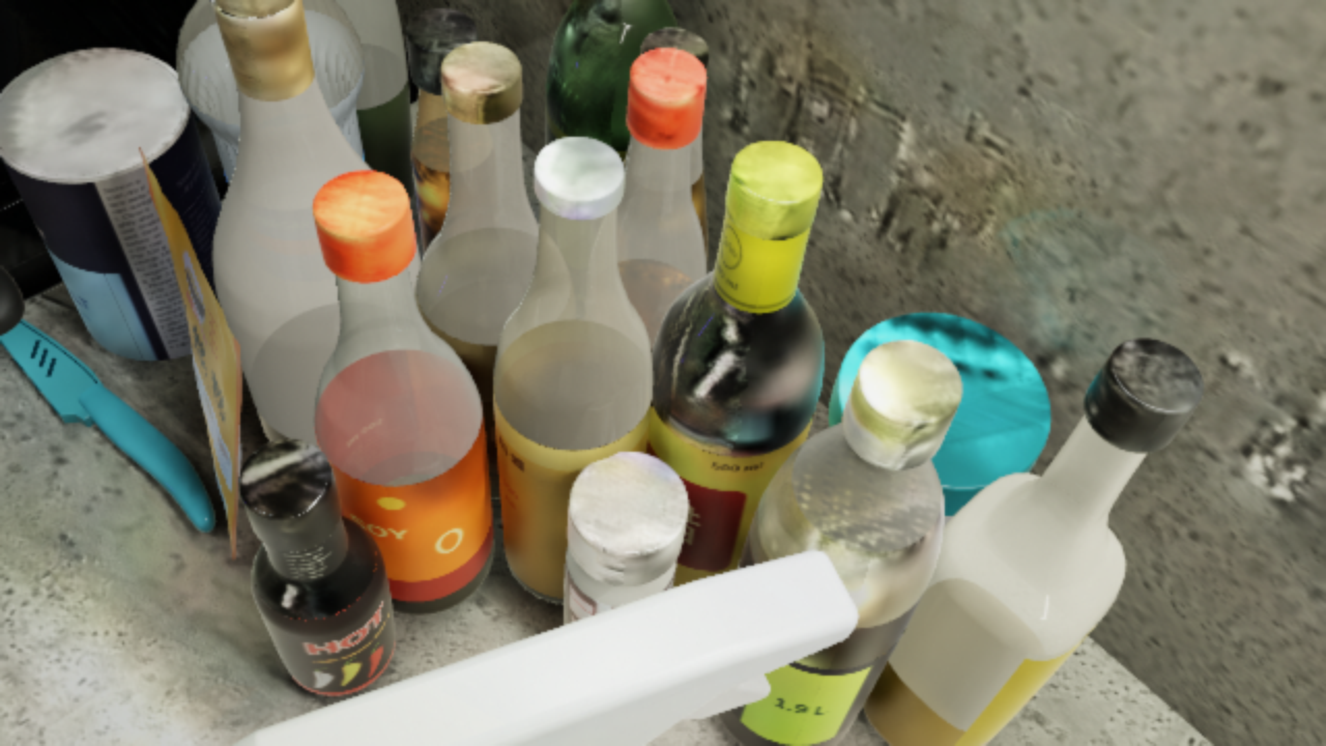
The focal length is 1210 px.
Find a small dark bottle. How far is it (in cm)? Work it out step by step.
Position in the image: (301, 604)
Opposite edges: (269, 630), (389, 590)
Apparent size = sqrt((389 - 269)^2 + (630 - 590)^2) = 126 px
Real size ≈ 4.9 cm
Distance = focal length * real size / apparent size = 1210 * 4.9 / 126 = 47.1 cm
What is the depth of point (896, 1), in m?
0.461
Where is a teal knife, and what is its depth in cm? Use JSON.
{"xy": [150, 450], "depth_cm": 59.0}
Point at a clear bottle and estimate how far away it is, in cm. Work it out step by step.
Position in the image: (585, 417)
Opposite edges: (493, 370), (652, 370)
Apparent size = 652 - 493 = 159 px
Real size ≈ 6.0 cm
Distance = focal length * real size / apparent size = 1210 * 6.0 / 159 = 45.7 cm
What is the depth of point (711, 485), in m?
0.485
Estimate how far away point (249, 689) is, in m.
0.539
